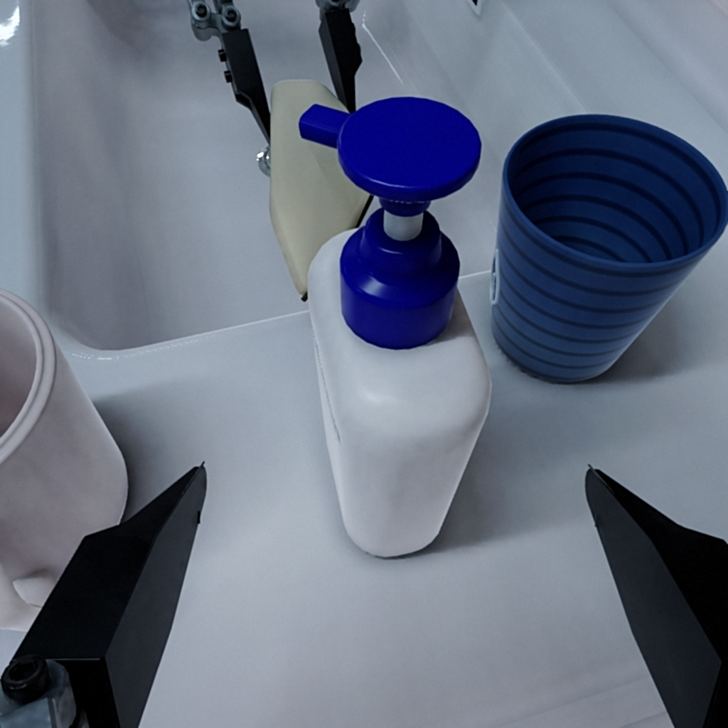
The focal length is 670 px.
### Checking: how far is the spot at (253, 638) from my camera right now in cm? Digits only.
24.3

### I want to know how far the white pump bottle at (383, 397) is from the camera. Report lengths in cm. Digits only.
16.8

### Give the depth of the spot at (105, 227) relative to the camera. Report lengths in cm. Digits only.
47.5

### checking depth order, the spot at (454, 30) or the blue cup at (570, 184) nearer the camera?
blue cup at (570, 184)

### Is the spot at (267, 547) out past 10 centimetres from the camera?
yes

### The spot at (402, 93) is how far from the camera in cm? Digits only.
65.0

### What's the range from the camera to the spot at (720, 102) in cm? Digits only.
40.5

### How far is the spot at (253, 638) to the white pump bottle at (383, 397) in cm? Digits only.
12.7

